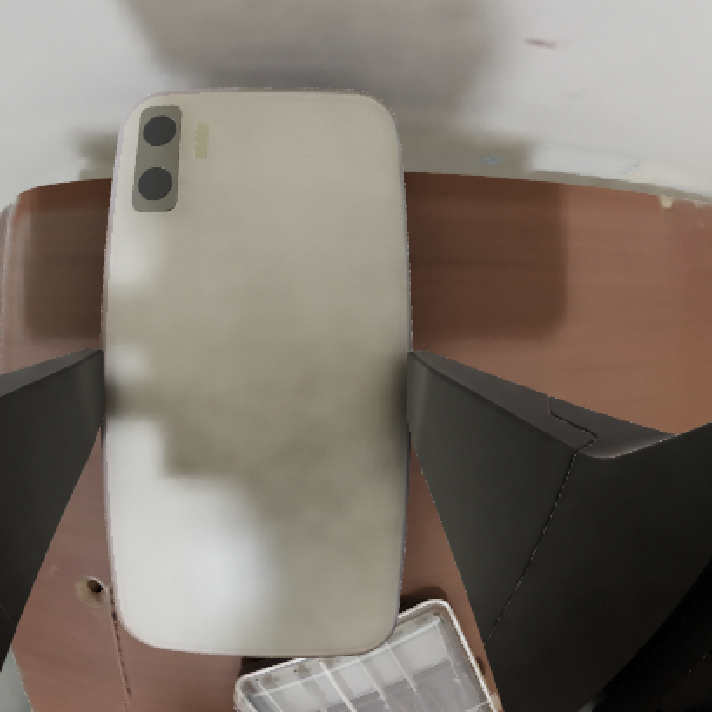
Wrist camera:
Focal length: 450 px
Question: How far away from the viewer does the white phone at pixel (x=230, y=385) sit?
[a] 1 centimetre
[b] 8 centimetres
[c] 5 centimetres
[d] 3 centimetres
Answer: [b]

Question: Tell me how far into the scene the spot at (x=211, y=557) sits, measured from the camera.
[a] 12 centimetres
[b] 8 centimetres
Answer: [b]

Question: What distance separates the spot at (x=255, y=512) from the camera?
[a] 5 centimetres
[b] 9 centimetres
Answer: [b]

